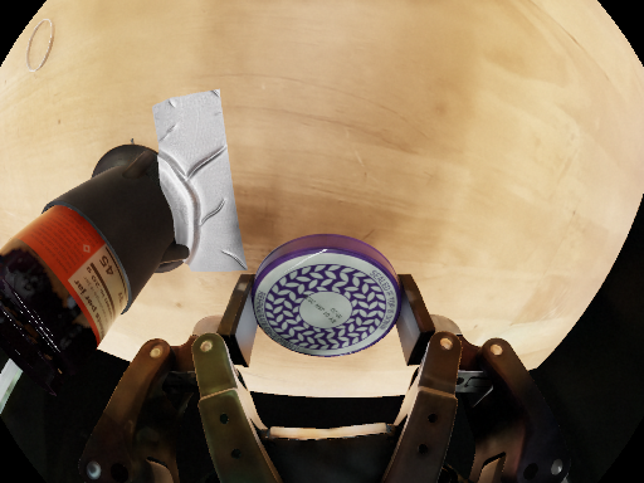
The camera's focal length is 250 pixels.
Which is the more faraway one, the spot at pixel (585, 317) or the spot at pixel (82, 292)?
spot at pixel (585, 317)
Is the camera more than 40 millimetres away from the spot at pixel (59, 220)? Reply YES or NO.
YES
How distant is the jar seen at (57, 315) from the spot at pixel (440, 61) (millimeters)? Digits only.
224
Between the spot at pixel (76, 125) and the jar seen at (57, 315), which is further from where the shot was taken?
spot at pixel (76, 125)
